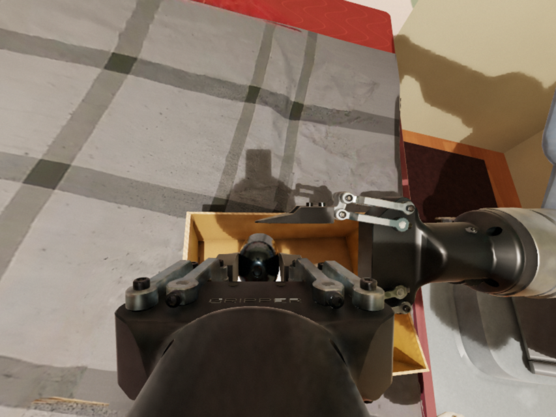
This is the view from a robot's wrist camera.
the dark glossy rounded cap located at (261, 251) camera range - 17.1cm
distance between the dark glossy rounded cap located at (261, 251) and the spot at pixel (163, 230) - 33.8cm
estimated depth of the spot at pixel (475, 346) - 61.2cm
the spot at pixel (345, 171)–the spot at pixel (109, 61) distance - 59.4cm
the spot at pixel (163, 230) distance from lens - 44.5cm
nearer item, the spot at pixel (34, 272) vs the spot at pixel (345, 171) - The spot at pixel (34, 272)
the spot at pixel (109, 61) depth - 55.2cm
